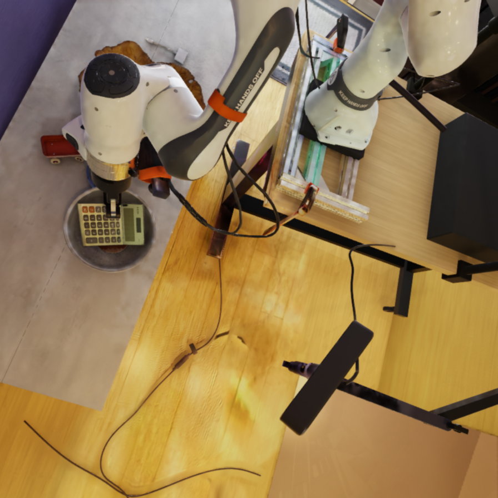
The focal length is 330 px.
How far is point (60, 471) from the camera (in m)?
1.40
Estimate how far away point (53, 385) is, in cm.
74.0
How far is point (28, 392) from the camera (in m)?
1.40
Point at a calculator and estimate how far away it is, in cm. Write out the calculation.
Location: (91, 225)
Edge pixels: (80, 224), (145, 223)
Apparent size = sqrt((145 - 80)**2 + (224 - 223)**2) = 65 px
Real size ~ 14.3 cm
Depth = focal length * real size / apparent size = 330 * 14.3 / 65 = 72.6 cm
